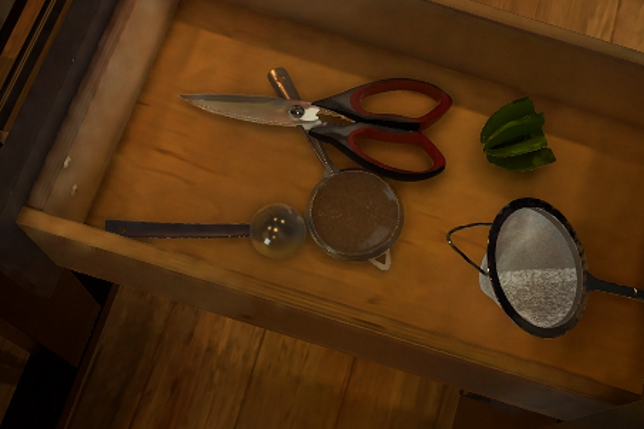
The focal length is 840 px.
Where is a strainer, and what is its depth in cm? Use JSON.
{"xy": [364, 196], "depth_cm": 64.2}
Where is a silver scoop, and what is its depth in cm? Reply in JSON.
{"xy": [279, 220], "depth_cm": 63.3}
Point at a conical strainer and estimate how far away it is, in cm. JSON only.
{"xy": [546, 301], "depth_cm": 62.5}
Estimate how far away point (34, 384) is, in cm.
100.6
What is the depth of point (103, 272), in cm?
61.5
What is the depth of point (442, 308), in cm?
64.3
